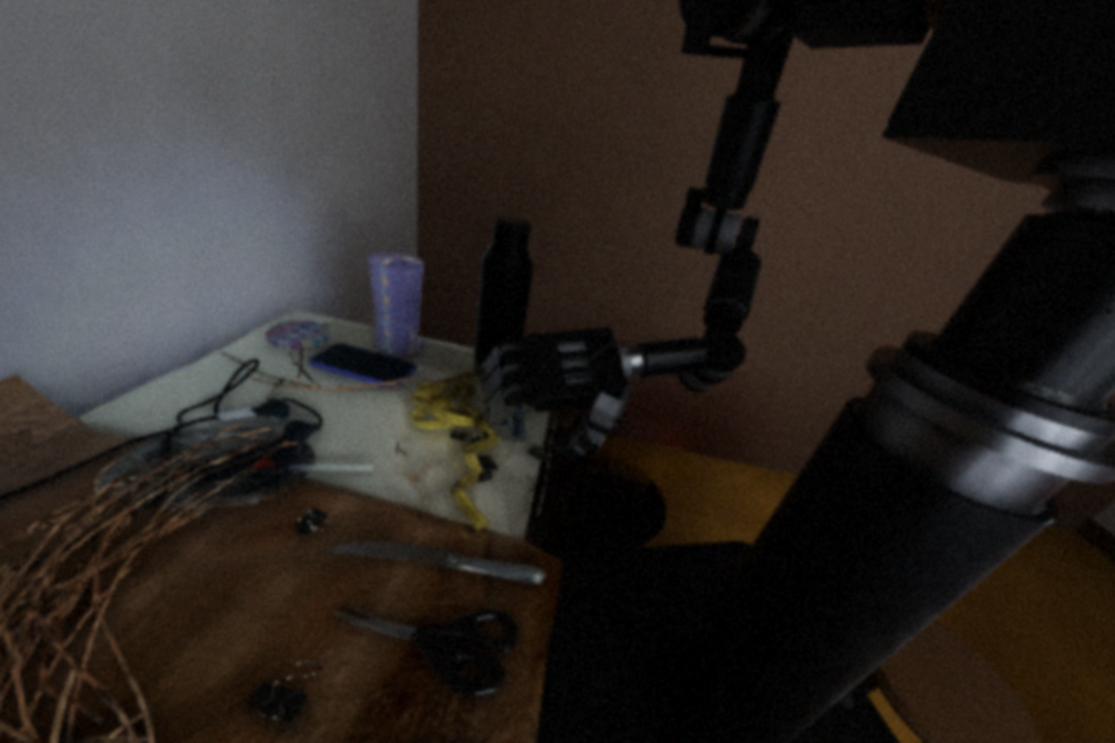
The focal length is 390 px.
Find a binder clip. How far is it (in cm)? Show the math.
Position in the image: (276, 706)
Edges: (255, 694), (302, 710)
Apparent span = sqrt((302 - 255)**2 + (710 - 694)**2) = 50 px
True span ~ 3.8 cm
Distance = focal length * true span / apparent span = 390 * 3.8 / 50 = 29.6 cm
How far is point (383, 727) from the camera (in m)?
0.299
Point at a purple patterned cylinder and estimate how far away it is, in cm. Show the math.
Position in the image: (391, 280)
Edges: (396, 253), (396, 356)
Apparent span = 356 - 253 = 103 px
True span ~ 18.8 cm
Distance = focal length * true span / apparent span = 390 * 18.8 / 103 = 71.2 cm
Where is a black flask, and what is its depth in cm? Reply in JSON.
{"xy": [513, 270], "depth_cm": 64.2}
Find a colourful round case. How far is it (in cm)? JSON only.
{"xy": [278, 338], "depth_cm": 68.5}
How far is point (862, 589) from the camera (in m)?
0.342
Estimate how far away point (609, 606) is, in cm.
70.6
